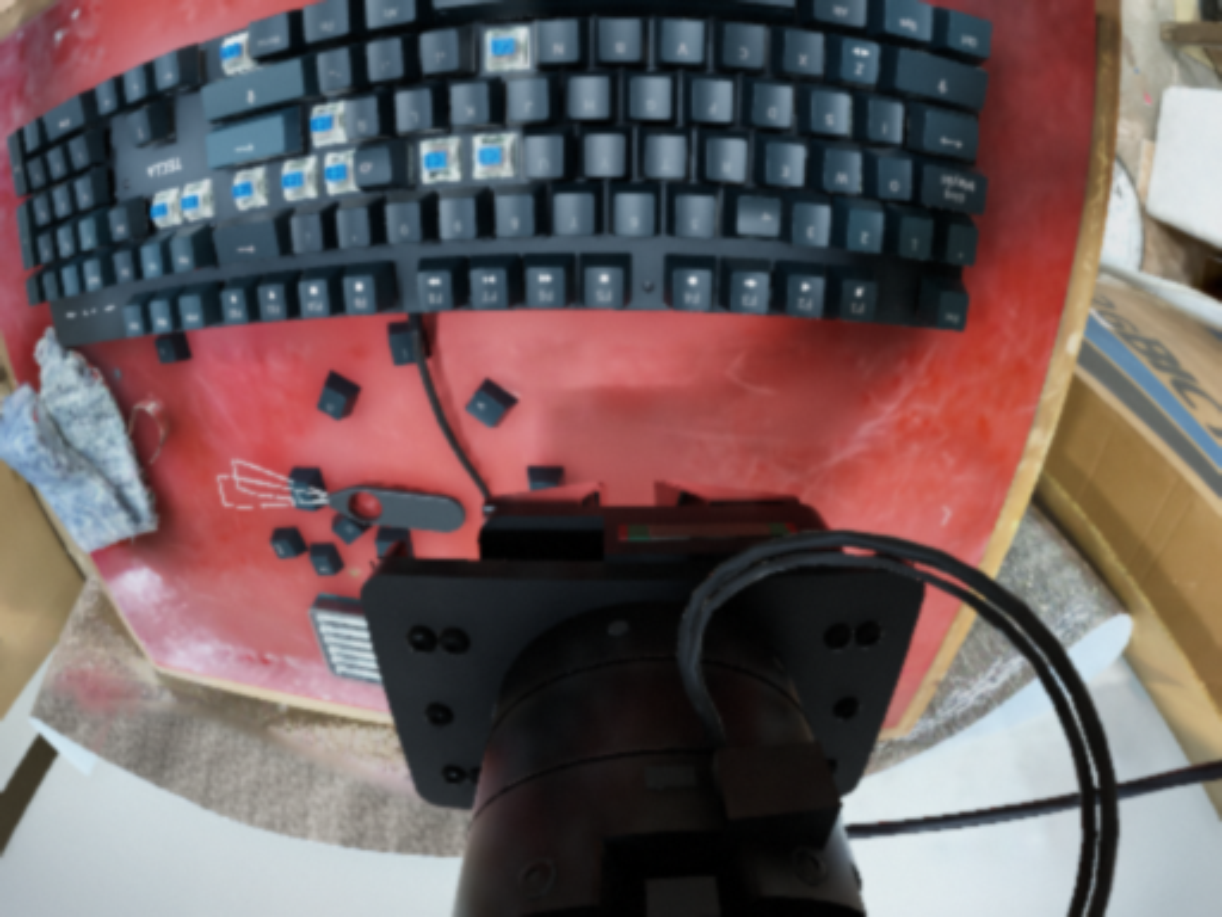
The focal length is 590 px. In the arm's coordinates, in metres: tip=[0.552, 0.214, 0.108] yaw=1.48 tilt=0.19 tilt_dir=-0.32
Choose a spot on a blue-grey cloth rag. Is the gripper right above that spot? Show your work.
Blue-grey cloth rag: at (82, 459)
Spot straight below the gripper: (633, 412)
Error right in the picture ≈ -0.336 m
Error up in the picture ≈ -0.019 m
Picture right, in the arm's axes = (cos(yaw), sin(yaw)) = (cos(1.48), sin(1.48)) = (0.091, 0.996)
Picture up, in the arm's axes = (-sin(yaw), cos(yaw)) = (-0.996, 0.091)
Move = error right × picture right + error up × picture up = -0.336 × (0.091, 0.996) + (-0.019) × (-0.996, 0.091) = (-0.012, -0.336) m
Target = tip + move = (0.552, 0.214) + (-0.012, -0.336) = (0.540, -0.122) m
Distance to move = √((-0.012)² + (-0.336)²) = 0.336 m
Lined up (within 0.02 m)? 0.336 ≥ 0.02, so no
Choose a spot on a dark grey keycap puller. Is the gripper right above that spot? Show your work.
Dark grey keycap puller: at (409, 509)
Spot straight below the gripper: (633, 412)
Error right in the picture ≈ -0.110 m
Error up in the picture ≈ -0.050 m
Picture right, in the arm's axes = (cos(yaw), sin(yaw)) = (cos(1.48), sin(1.48)) = (0.091, 0.996)
Picture up, in the arm's axes = (-sin(yaw), cos(yaw)) = (-0.996, 0.091)
Move = error right × picture right + error up × picture up = -0.110 × (0.091, 0.996) + (-0.050) × (-0.996, 0.091) = (0.040, -0.114) m
Target = tip + move = (0.552, 0.214) + (0.040, -0.114) = (0.592, 0.100) m
Distance to move = √(0.040² + (-0.114)²) = 0.121 m
Lined up (within 0.02 m)? 0.121 ≥ 0.02, so no
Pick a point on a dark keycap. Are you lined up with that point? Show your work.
Dark keycap: at (368, 173)
Spot straight below the gripper: (633, 412)
Error right in the picture ≈ -0.089 m
Error up in the picture ≈ 0.110 m
Picture right, in the arm's axes = (cos(yaw), sin(yaw)) = (cos(1.48), sin(1.48)) = (0.091, 0.996)
Picture up, in the arm's axes = (-sin(yaw), cos(yaw)) = (-0.996, 0.091)
Move = error right × picture right + error up × picture up = -0.089 × (0.091, 0.996) + 0.110 × (-0.996, 0.091) = (-0.118, -0.079) m
Target = tip + move = (0.552, 0.214) + (-0.118, -0.079) = (0.434, 0.135) m
Distance to move = √((-0.118)² + (-0.079)²) = 0.142 m
Lined up (within 0.02 m)? 0.142 ≥ 0.02, so no
